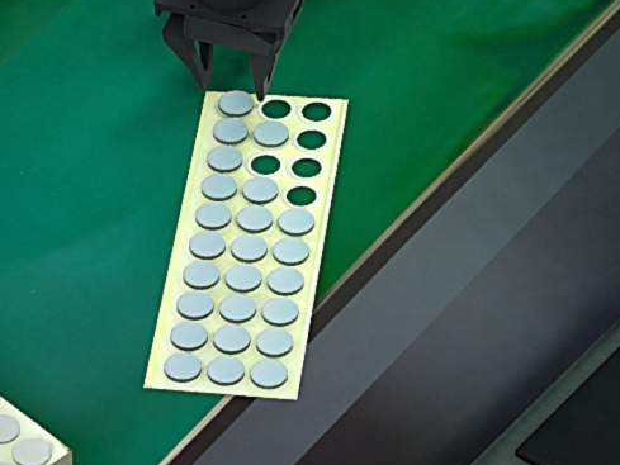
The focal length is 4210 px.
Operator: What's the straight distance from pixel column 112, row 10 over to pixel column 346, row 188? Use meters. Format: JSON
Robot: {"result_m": 0.27}
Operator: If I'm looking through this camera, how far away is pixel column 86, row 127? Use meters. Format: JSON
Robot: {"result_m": 3.19}
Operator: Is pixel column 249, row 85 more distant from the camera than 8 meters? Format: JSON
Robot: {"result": false}
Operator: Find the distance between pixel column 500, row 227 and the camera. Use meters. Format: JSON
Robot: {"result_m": 4.16}
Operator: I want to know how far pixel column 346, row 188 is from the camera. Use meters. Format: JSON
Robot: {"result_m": 3.14}
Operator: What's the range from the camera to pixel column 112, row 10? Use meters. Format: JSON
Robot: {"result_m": 3.29}
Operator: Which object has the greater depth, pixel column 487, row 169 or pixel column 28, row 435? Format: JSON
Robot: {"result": "pixel column 487, row 169"}
